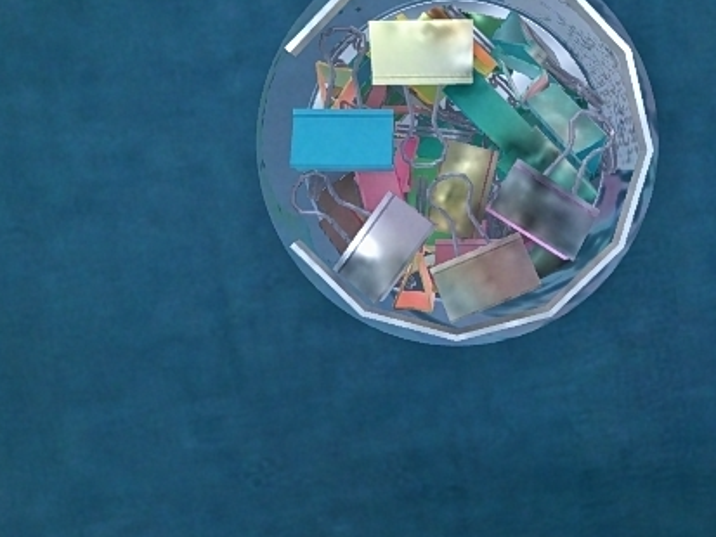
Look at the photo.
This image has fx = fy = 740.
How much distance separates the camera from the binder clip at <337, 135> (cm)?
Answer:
19 centimetres.
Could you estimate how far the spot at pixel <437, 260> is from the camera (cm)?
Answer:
21 centimetres.
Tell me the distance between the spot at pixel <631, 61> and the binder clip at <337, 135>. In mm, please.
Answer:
74 millimetres.
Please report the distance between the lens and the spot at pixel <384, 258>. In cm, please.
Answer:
19 centimetres.
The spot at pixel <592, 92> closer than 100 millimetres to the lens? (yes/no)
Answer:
No.
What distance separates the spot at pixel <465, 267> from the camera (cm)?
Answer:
19 centimetres.
